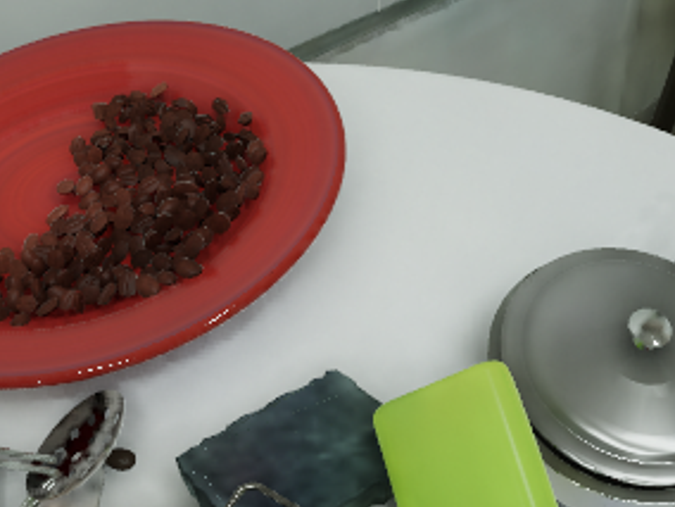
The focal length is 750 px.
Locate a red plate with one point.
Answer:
(20, 139)

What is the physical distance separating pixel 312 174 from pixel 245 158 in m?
0.051

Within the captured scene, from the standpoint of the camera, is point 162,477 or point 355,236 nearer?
point 162,477

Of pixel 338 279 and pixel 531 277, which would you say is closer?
pixel 531 277

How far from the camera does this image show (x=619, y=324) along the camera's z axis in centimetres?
23.6

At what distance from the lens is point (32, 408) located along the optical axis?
0.258 m

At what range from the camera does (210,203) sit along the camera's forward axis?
1.067ft

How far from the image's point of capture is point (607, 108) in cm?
133.7

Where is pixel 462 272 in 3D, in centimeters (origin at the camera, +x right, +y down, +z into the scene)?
(5.1, 0.7, 30.3)

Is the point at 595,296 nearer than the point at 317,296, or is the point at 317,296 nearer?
the point at 595,296

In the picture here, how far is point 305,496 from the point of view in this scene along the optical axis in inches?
8.52

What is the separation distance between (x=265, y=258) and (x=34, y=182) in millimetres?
144

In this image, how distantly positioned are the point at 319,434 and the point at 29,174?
214 millimetres

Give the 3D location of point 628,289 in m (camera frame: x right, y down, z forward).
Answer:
(0.101, 0.012, 0.248)

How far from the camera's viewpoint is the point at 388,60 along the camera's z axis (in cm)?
86.1

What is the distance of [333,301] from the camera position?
29.4cm

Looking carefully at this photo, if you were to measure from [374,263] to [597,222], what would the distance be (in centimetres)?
10.4

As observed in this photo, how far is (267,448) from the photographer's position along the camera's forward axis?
0.228 meters
